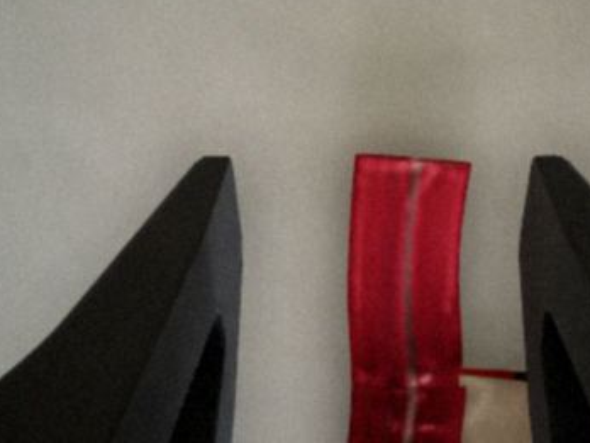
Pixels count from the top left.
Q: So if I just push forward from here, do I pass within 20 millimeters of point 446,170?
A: Yes.
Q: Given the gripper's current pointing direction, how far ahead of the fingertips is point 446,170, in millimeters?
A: Roughly 8 millimeters.
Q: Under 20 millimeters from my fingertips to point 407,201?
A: Yes.
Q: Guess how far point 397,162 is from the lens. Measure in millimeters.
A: Roughly 109 millimeters.
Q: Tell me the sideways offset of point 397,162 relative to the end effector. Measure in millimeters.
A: Right 2 millimeters.
